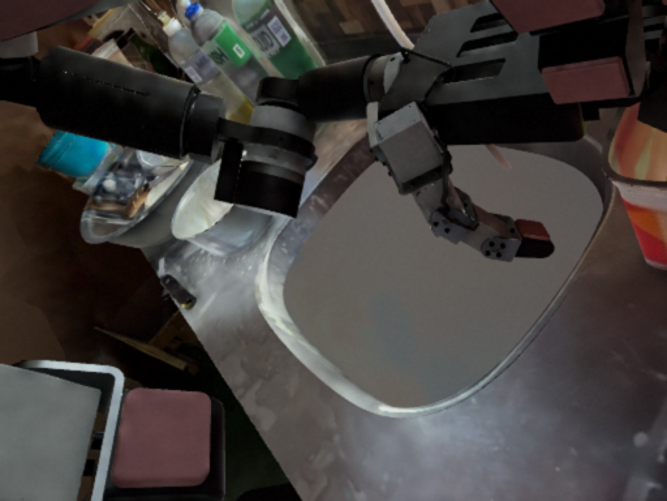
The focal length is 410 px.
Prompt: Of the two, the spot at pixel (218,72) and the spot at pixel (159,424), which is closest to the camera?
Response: the spot at pixel (159,424)

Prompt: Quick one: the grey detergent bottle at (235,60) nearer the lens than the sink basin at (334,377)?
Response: nope

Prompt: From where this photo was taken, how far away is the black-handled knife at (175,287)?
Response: 65.3 centimeters

